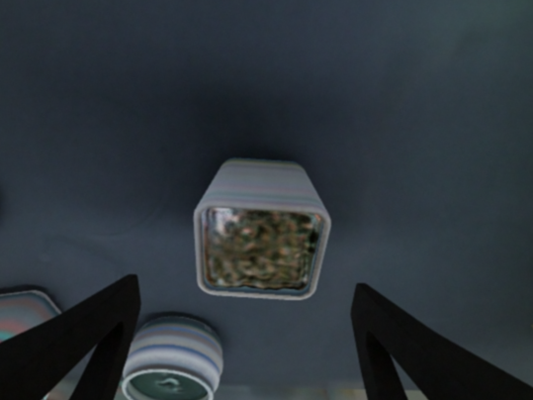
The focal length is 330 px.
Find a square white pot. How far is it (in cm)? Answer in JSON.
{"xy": [245, 230], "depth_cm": 12.4}
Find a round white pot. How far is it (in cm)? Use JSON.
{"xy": [193, 367], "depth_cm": 19.5}
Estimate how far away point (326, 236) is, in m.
0.120
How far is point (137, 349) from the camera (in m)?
0.203
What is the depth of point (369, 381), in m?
0.095
